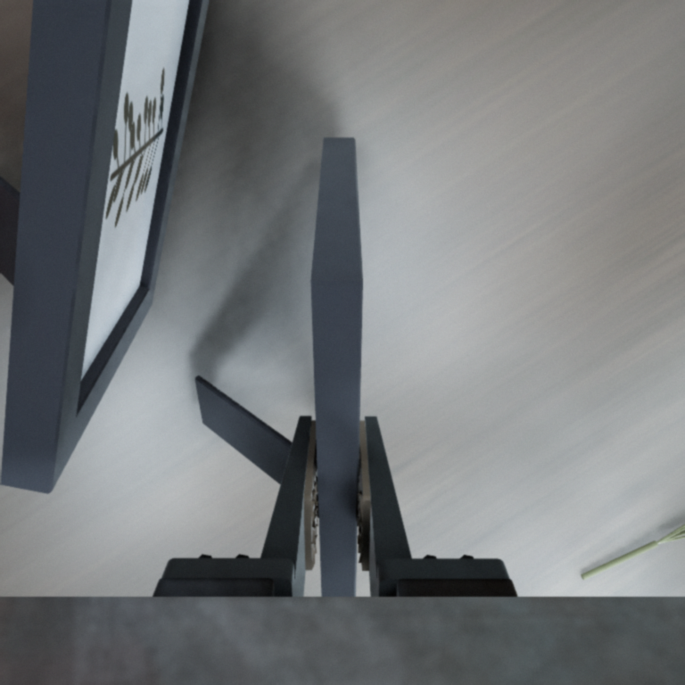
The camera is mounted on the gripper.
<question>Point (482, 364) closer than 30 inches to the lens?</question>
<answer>yes</answer>
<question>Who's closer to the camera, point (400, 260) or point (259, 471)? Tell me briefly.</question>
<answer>Looking at point (400, 260) and point (259, 471), what sits nearer the lens is point (400, 260).</answer>
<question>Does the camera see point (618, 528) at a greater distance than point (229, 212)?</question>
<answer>yes</answer>
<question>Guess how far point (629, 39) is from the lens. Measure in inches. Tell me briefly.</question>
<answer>The distance between the lens and point (629, 39) is 10.2 inches.</answer>
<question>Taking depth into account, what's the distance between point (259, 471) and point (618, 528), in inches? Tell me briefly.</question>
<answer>From point (259, 471) to point (618, 528) it is 13.4 inches.</answer>
